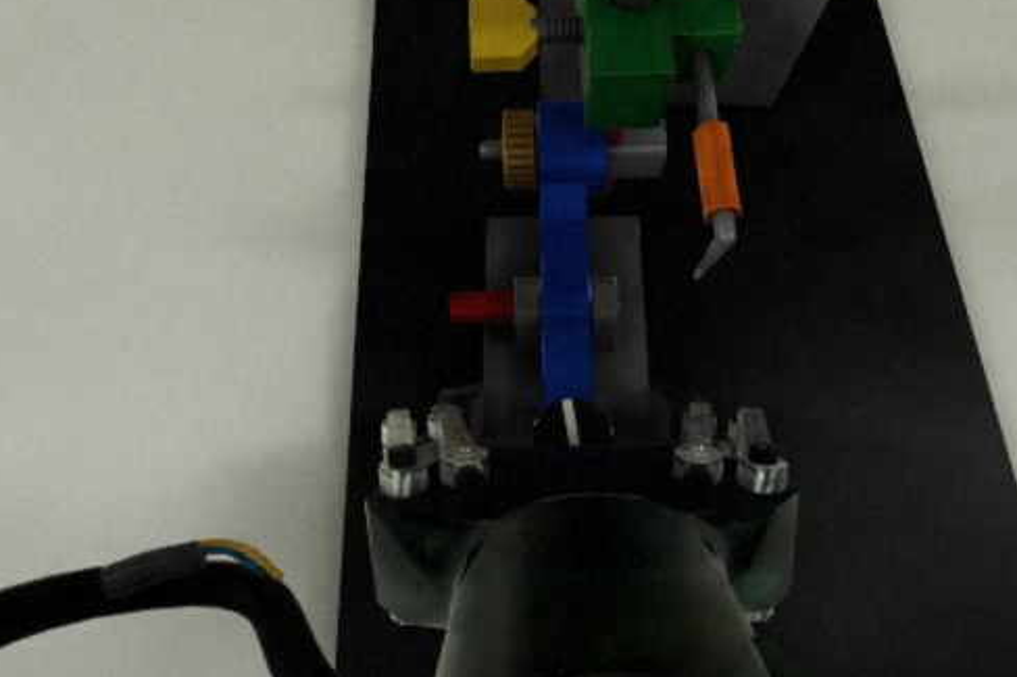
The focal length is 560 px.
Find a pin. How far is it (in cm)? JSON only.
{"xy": [505, 305], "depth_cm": 20.7}
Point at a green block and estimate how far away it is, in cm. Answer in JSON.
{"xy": [676, 28], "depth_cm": 15.0}
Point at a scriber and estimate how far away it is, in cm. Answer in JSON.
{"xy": [707, 146], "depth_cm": 14.6}
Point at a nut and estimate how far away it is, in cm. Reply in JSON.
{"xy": [517, 176], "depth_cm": 20.7}
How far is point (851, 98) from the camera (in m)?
0.29
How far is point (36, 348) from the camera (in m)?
0.27
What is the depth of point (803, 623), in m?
0.22
